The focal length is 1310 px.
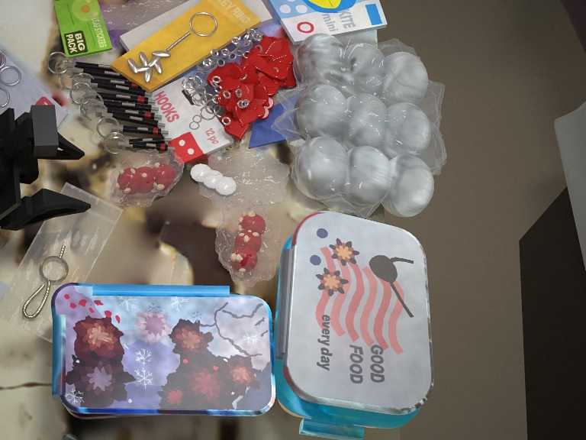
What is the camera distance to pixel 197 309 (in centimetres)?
126.9

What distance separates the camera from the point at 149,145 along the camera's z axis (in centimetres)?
141.5

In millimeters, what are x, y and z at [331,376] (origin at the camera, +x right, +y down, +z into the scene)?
(36, 148, 1235)

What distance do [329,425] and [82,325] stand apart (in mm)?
255

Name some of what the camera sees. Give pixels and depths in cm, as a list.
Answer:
- clear plastic bag [137, 176]: 137.2 cm
- yellow keychain card [143, 66]: 143.6 cm

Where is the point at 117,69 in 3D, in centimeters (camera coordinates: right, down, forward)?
(-19.4, -16.5, 143.8)

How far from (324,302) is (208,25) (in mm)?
389

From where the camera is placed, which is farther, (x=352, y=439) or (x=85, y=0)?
(x=85, y=0)

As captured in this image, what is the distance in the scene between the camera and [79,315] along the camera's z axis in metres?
1.25

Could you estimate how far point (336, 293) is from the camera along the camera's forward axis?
126.5 cm

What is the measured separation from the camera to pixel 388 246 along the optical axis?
129.1 cm

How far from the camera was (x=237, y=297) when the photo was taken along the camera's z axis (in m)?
1.28

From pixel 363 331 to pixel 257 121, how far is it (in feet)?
1.03

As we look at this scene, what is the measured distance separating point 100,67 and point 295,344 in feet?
1.35

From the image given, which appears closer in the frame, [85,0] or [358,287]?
[358,287]

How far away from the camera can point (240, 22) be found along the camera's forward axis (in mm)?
1483

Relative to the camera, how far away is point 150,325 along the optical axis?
1.26 meters
